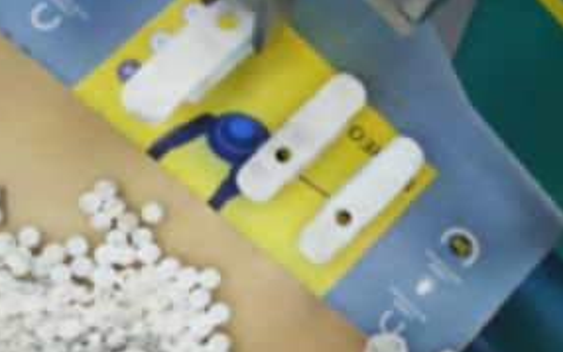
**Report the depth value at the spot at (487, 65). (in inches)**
39.8 in

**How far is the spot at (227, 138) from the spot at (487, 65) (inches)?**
39.4 in

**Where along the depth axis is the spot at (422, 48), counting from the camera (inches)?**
10.7 in

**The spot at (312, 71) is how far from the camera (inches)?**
9.8 in

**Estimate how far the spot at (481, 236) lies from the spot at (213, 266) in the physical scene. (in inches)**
6.5 in

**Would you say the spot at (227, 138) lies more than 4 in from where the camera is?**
yes

